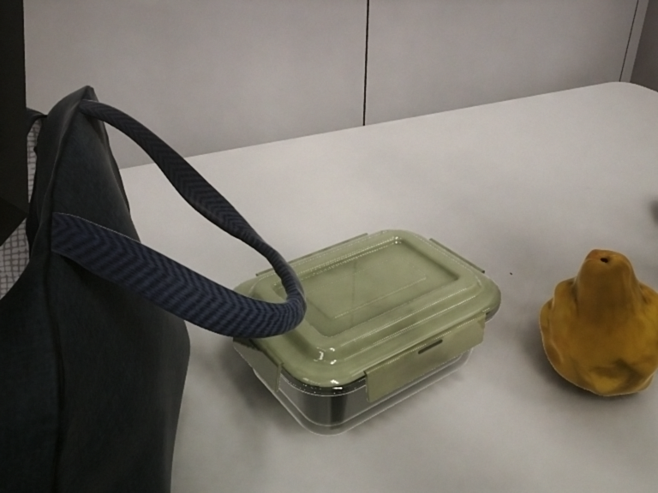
Q: What's the depth of the yellow pear at 582,314 in this frame, in m? A rough figure will do. Digits only.
A: 0.36
Q: How far does the camera sit from the surface at 519,103, in m? A rough figure will do. Digits only.
A: 0.80
Q: the surface at 361,442 vs the surface at 26,181, which is further away
A: surface at 361,442
Q: Quick one: depth of the surface at 487,68, in m? A rough figure will do. Digits only.
A: 0.78
Q: Is it the surface at 290,462 or the surface at 121,126 that's closer to the camera?
A: surface at 121,126
Q: Where along the depth axis is the surface at 634,50, counting from the camera, in m? A rough figure will do. Digits only.
A: 0.88
Q: distance the yellow pear at 582,314 and the surface at 121,126
(in m) A rough figure will do. Digits only.
A: 0.26
